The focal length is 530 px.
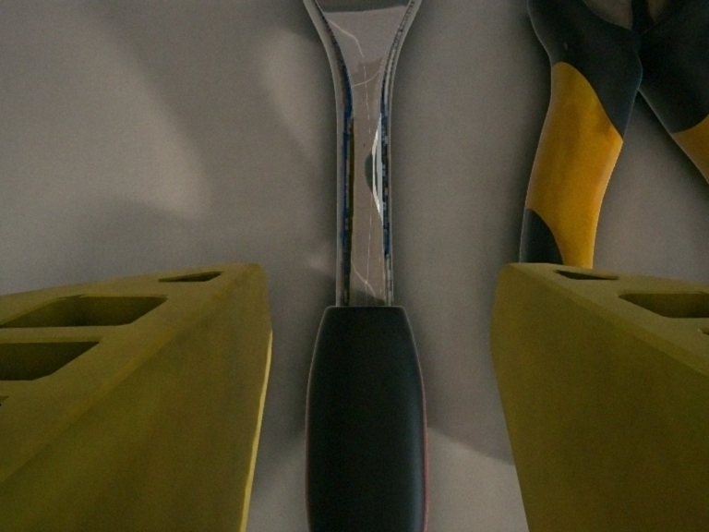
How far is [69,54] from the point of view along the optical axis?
107 mm

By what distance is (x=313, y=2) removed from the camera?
0.091 m

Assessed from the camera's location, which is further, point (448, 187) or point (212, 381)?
point (448, 187)

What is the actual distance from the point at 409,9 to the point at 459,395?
0.250 ft

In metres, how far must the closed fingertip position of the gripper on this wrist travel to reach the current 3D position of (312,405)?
0.033

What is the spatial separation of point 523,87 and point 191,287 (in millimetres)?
83

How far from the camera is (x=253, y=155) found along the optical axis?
0.356ft

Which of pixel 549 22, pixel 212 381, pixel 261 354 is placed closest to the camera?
pixel 212 381

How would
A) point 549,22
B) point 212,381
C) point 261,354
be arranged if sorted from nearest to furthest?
point 212,381 < point 261,354 < point 549,22

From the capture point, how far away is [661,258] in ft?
0.361

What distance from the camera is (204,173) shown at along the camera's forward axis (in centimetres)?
10.9

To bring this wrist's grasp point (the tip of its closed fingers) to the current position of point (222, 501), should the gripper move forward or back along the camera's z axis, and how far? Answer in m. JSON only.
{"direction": "back", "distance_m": 0.025}

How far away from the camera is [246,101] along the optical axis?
0.108 m

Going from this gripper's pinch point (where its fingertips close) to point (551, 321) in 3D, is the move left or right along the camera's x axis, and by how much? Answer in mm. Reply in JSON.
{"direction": "right", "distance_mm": 16}

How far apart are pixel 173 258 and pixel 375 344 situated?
0.153 ft

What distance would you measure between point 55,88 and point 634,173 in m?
0.119

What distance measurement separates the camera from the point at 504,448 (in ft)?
0.374

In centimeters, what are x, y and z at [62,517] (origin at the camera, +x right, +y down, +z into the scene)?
(-1.4, 1.2, 2.5)

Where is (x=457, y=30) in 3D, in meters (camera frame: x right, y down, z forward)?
(0.021, -0.047, 0.106)

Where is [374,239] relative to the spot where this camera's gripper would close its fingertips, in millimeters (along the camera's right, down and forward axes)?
(0, -9, 24)

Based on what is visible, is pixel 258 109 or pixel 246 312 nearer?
pixel 246 312

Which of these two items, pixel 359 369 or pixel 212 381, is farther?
pixel 359 369

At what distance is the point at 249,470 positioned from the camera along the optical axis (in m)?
0.064

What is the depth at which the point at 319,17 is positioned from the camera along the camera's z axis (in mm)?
92

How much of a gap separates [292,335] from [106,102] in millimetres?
61

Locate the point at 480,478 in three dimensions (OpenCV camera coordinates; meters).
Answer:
(0.027, 0.046, 0.115)
